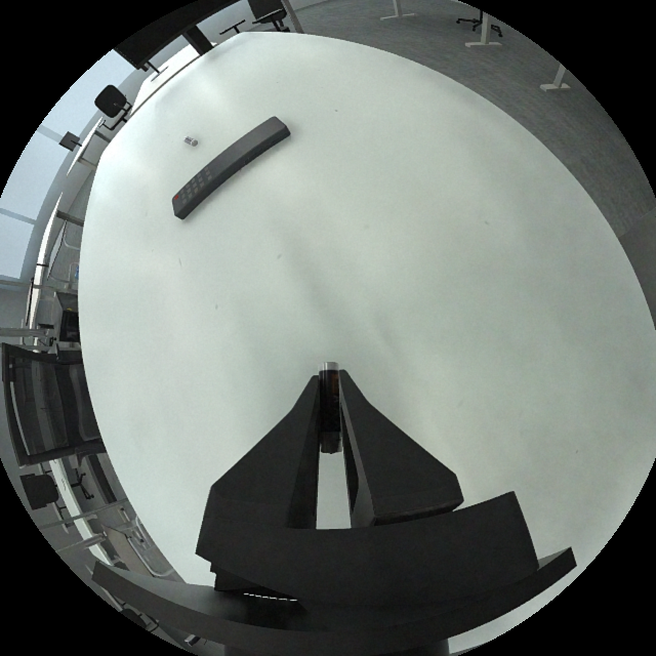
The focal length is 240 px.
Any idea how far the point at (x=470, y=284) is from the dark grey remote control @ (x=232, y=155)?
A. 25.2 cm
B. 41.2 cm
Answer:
A
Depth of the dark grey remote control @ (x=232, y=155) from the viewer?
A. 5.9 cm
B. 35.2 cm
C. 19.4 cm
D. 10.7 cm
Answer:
C
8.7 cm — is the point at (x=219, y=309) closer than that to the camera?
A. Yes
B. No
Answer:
B
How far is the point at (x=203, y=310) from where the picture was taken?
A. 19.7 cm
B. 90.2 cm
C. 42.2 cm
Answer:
A
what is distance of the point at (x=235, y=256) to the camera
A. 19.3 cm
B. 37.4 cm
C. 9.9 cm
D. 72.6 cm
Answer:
A
